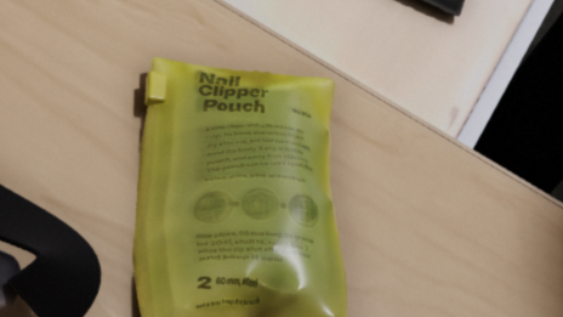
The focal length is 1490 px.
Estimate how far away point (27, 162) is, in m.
0.457
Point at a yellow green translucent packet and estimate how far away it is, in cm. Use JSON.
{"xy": [235, 241], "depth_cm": 44.0}
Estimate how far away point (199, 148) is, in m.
0.461
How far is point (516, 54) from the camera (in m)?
0.643
